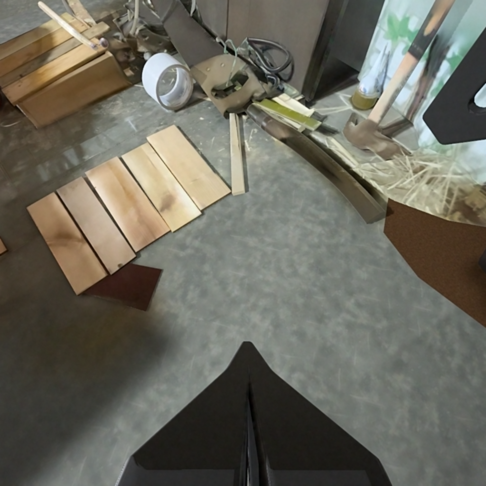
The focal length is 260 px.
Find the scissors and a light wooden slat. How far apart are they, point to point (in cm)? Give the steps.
Scissors: at (269, 73), depth ≈ 56.7 cm
Light wooden slat: at (125, 194), depth ≈ 49.6 cm
Difference across the image ≈ 39.2 cm
Depth difference = 56.7 - 49.6 = 7.1 cm
Distance = √(difference across the image² + depth difference²) = √(39.2² + 7.1²) = 39.8 cm
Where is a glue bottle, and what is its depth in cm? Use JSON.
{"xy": [365, 85], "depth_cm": 56.2}
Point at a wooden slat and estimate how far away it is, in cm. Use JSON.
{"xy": [101, 239], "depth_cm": 45.6}
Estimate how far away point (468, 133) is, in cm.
9.2
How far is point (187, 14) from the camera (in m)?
0.64
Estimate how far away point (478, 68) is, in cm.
8.0
